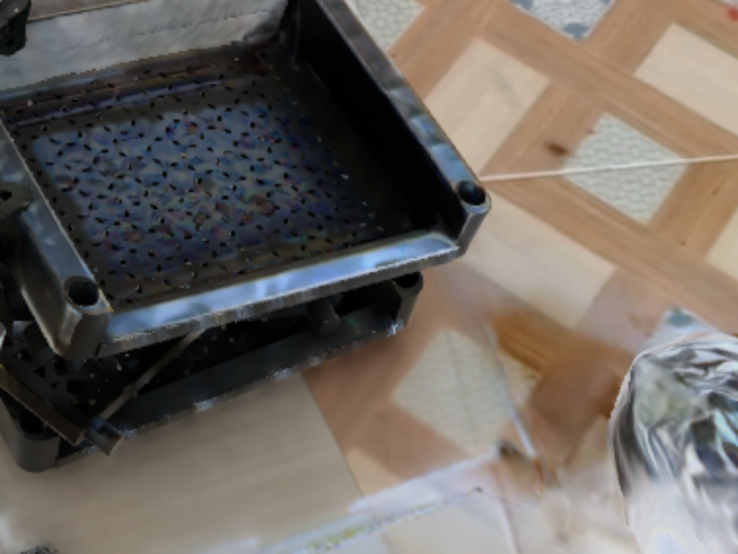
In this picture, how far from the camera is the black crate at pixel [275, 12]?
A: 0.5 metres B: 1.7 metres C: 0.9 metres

B

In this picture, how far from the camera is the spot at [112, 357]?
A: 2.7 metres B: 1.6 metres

B

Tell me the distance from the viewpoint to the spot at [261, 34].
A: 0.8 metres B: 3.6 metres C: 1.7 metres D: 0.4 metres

C

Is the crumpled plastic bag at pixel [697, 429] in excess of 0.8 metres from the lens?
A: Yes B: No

A

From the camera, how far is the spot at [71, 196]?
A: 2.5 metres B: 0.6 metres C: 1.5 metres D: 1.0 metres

C

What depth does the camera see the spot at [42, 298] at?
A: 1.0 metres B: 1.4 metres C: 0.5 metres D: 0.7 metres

B

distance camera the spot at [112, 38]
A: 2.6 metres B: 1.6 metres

B

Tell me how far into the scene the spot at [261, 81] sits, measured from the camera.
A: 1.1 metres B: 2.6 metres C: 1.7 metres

C

